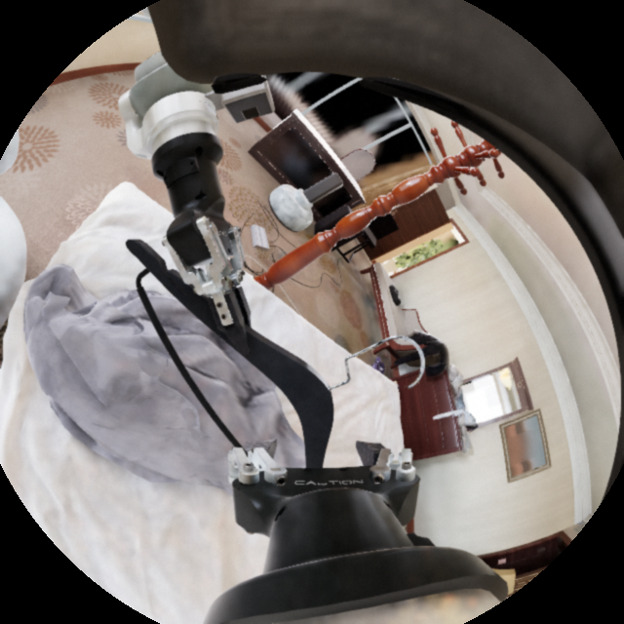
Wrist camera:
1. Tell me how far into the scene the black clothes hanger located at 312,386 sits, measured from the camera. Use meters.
From where the picture was taken, the black clothes hanger located at 312,386 is about 0.215 meters away.
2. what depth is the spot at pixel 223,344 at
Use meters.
Measured from the camera, the spot at pixel 223,344 is 0.523 meters away.
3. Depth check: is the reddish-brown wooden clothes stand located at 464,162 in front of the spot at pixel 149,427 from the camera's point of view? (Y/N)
N
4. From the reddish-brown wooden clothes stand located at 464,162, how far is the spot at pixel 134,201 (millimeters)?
The segment joining the reddish-brown wooden clothes stand located at 464,162 and the spot at pixel 134,201 has a length of 968 millimeters.
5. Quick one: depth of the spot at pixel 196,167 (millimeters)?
The camera is separated from the spot at pixel 196,167 by 151 millimeters.
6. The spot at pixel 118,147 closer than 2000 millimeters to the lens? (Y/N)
Y
